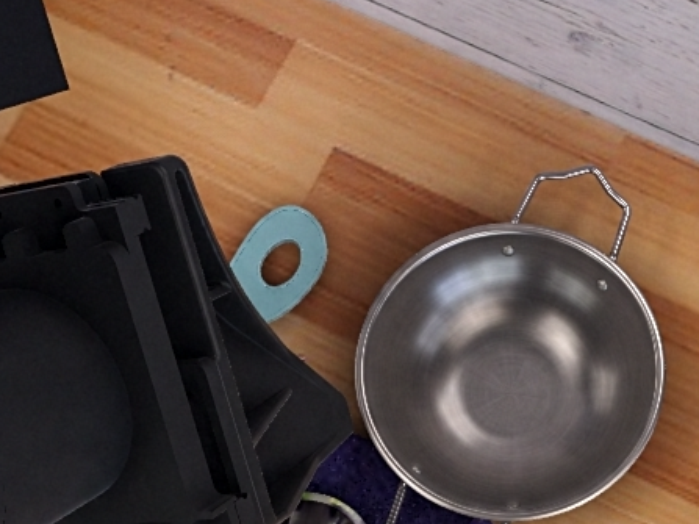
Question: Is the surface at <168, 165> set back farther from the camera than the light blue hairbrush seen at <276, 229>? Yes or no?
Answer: No.

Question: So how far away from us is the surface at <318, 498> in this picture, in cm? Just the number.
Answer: 54.0

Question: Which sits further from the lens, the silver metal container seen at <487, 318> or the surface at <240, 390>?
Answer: silver metal container seen at <487, 318>

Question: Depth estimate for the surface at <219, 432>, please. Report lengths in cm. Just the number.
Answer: 43.3

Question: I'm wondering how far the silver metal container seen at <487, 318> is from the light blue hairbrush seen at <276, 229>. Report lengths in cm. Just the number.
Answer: 8.0

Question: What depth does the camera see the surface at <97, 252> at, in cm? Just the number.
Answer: 41.3

